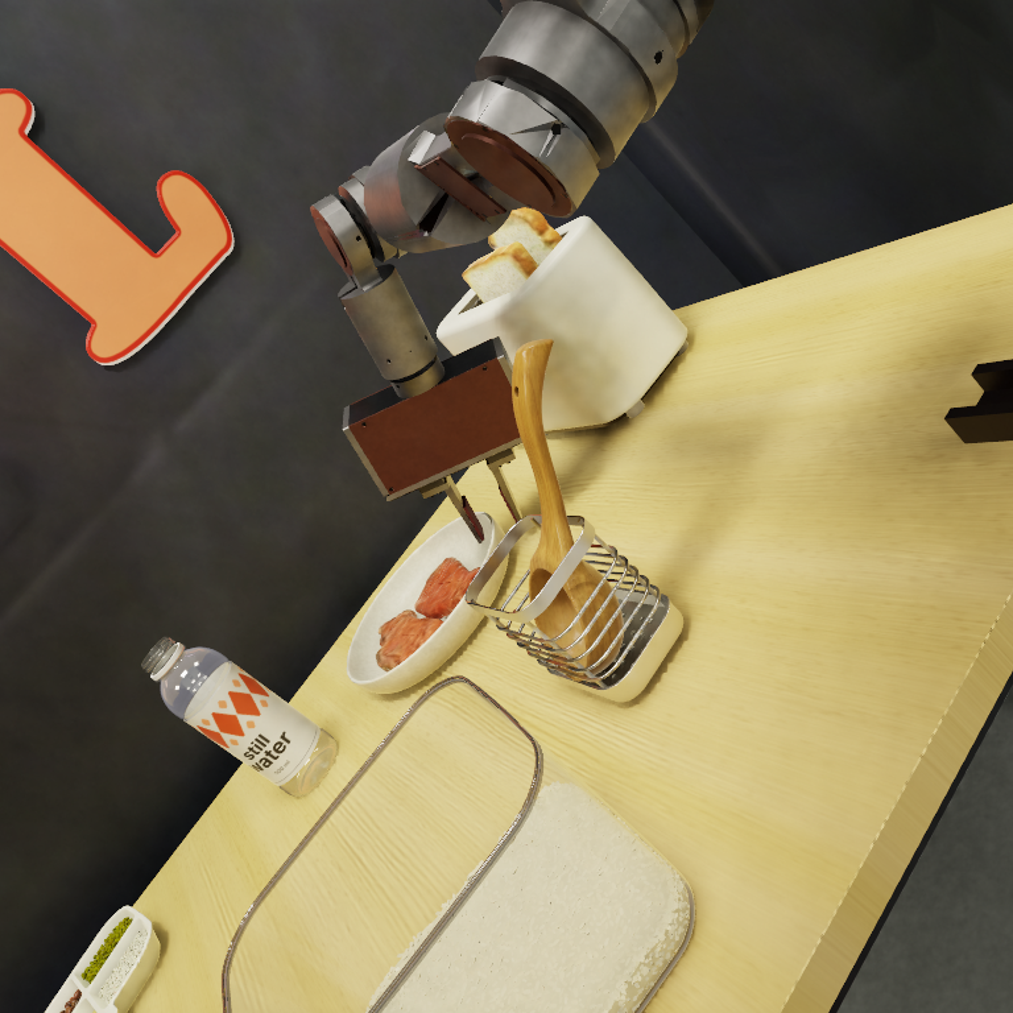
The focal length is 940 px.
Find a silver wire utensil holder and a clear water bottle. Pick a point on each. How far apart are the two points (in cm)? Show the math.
Silver wire utensil holder: at (623, 677), depth ≈ 58.1 cm
Clear water bottle: at (289, 753), depth ≈ 86.0 cm
Offset in the image plane ≈ 28.6 cm
Depth offset = 86.0 − 58.1 = 27.9 cm
Straight-line distance = √(offset in the image plane² + depth offset²) = √(28.6² + 27.9²) = 40.0 cm
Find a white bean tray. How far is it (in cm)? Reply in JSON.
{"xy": [139, 975], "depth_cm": 86.0}
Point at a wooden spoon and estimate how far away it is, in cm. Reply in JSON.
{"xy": [563, 541], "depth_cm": 58.8}
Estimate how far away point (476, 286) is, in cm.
95.6
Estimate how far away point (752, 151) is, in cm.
126.2
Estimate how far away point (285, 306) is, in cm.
113.4
